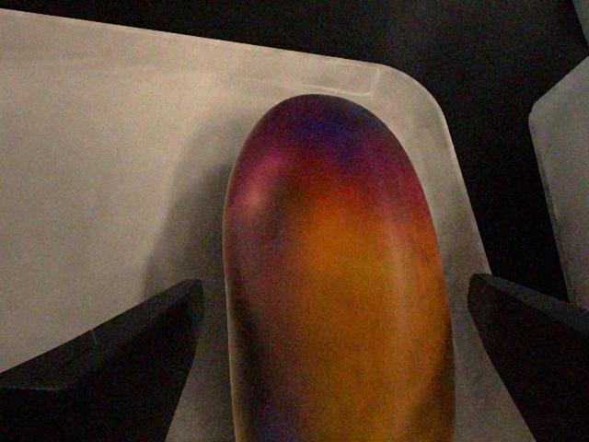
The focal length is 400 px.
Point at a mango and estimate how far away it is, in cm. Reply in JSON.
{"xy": [370, 319], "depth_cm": 8.8}
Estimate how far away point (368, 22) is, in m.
0.227
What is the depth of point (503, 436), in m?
0.139
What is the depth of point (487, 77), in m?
0.232
